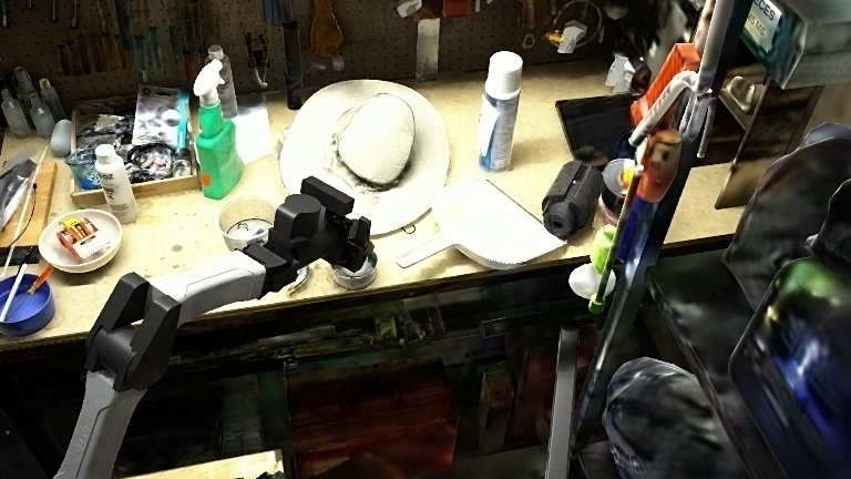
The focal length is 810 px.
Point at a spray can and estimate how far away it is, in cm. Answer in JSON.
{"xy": [495, 131], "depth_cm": 161.7}
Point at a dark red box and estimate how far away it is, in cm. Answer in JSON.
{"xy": [389, 403], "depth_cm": 185.4}
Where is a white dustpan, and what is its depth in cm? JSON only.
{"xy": [501, 245], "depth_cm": 156.1}
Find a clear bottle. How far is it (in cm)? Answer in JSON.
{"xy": [51, 101], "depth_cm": 168.9}
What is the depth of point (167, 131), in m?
1.695
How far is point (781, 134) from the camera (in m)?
1.529
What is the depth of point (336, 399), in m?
1.854
